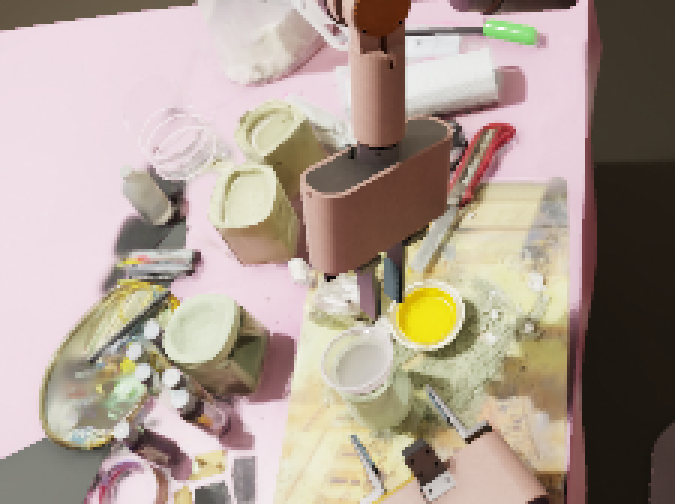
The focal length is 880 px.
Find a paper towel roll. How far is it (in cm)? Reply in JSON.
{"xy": [472, 67], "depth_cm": 106.5}
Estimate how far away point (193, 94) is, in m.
1.243
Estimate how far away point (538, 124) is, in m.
1.073
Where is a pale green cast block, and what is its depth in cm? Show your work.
Location: (244, 199)
Edges: (229, 171), (275, 263)
Apparent size = √((275 − 229)² + (263 − 171)²) = 103 px
Physical size ≈ 12.3 cm
Distance = focal length × physical size ÷ apparent size = 880 × 12.3 ÷ 103 = 105.1 cm
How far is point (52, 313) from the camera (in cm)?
109.4
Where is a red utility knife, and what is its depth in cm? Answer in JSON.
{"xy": [484, 157], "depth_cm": 104.3}
